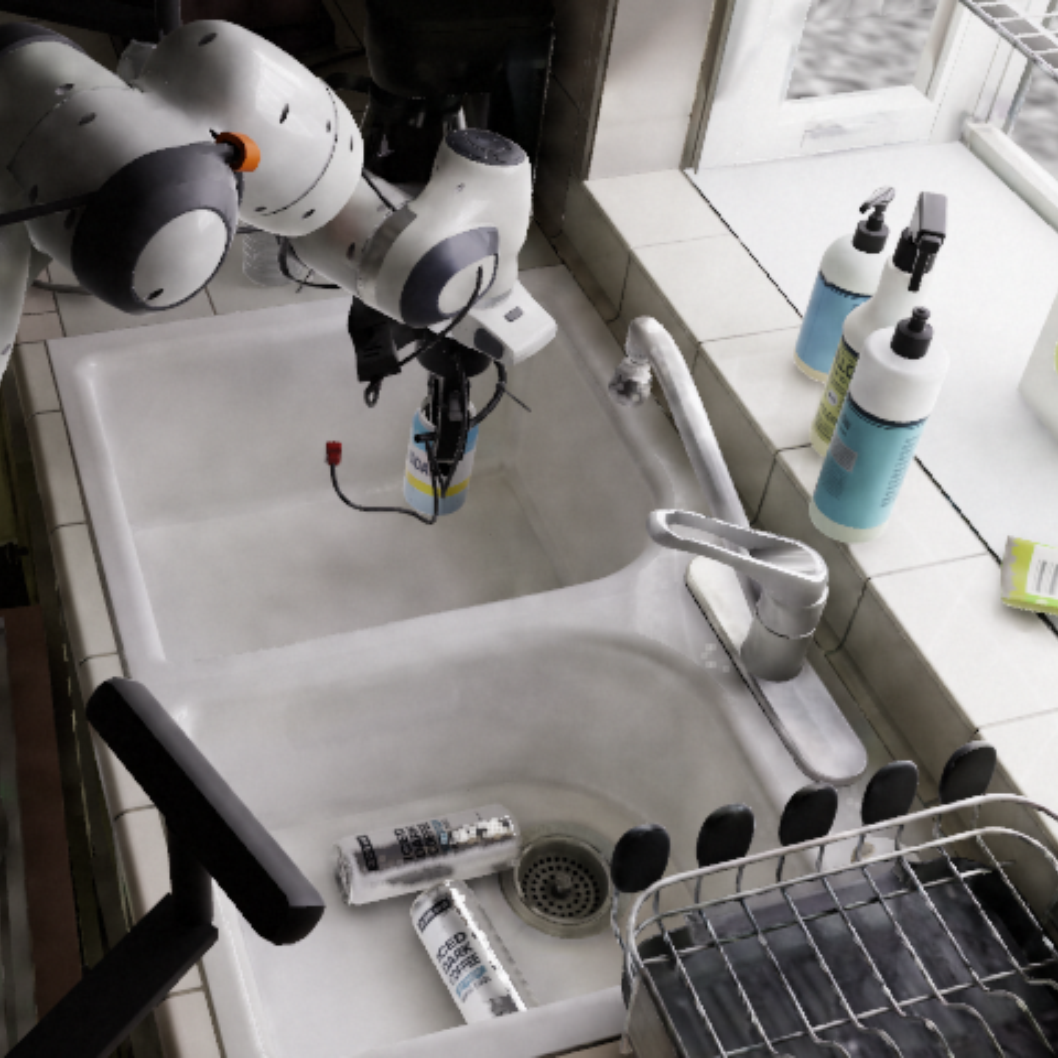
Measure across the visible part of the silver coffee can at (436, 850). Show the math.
Real size: about 16.3 cm
Endpoints: (334, 874), (519, 831)
Size in pixels = sqrt((519 - 334)^2 + (874 - 831)^2) = 190 px
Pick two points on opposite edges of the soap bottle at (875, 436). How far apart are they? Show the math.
Real size: about 6.1 cm
Endpoints: (837, 423), (916, 450)
Size in pixels = sqrt((916 - 837)^2 + (450 - 423)^2) = 83 px
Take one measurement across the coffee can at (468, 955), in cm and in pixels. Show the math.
Real size: about 5.5 cm
Endpoints: (441, 972), (500, 937)
Size in pixels = sqrt((500 - 441)^2 + (972 - 937)^2) = 69 px
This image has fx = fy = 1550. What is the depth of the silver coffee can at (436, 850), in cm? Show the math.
Depth = focal length * real size / size in pixels = 1550 * 16.3 / 190 = 133.0 cm
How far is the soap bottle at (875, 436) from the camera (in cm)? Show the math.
Depth = focal length * real size / size in pixels = 1550 * 6.1 / 83 = 113.9 cm
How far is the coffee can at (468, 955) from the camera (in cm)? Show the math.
Depth = focal length * real size / size in pixels = 1550 * 5.5 / 69 = 123.6 cm
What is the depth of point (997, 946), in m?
1.067
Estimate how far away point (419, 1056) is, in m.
1.015
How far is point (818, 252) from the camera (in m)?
1.528
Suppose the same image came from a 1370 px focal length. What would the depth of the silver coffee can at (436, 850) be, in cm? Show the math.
Depth = focal length * real size / size in pixels = 1370 * 16.3 / 190 = 117.5 cm
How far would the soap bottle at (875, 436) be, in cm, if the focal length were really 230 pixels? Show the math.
Depth = focal length * real size / size in pixels = 230 * 6.1 / 83 = 16.9 cm
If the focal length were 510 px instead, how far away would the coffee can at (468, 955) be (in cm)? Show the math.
Depth = focal length * real size / size in pixels = 510 * 5.5 / 69 = 40.7 cm
